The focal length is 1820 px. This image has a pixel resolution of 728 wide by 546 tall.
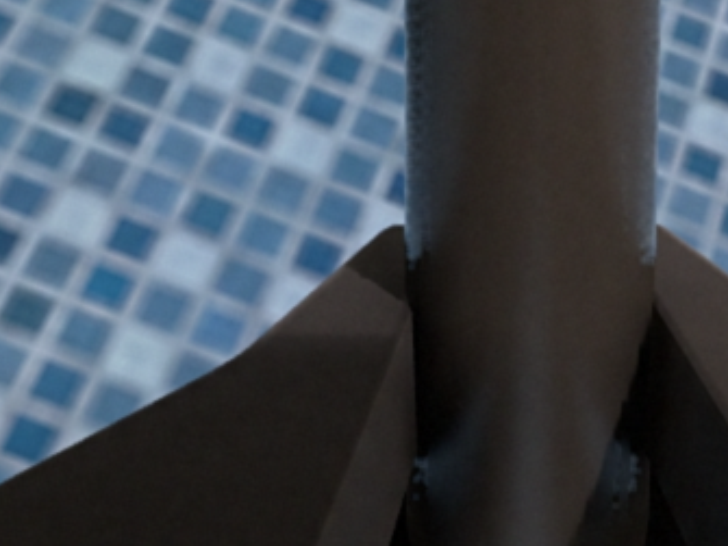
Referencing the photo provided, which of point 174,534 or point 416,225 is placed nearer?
point 174,534

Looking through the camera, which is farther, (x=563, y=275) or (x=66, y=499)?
(x=563, y=275)

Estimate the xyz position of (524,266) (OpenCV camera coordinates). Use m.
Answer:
(0.008, 0.000, 0.086)

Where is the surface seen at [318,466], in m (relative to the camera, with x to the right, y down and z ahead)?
(-0.002, 0.007, 0.069)

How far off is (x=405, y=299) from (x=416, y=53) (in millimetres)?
17

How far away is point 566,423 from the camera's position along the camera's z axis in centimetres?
9.3

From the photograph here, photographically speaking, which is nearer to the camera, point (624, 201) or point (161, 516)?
point (161, 516)

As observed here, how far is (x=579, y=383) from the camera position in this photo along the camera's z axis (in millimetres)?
92

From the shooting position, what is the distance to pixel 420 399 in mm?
97

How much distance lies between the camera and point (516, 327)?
0.089m

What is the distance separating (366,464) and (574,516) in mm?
26

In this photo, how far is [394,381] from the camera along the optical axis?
87 millimetres

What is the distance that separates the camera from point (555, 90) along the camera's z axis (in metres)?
0.079

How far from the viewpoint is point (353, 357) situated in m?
0.084

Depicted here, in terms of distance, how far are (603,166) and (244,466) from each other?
2.4 centimetres

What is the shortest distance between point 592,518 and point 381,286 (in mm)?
17

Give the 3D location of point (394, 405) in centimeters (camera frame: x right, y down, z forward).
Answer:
(0.1, 0.6, 8.7)

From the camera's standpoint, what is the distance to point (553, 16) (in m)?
0.077

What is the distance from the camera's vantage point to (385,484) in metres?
0.084

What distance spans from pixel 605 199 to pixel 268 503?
0.087 feet
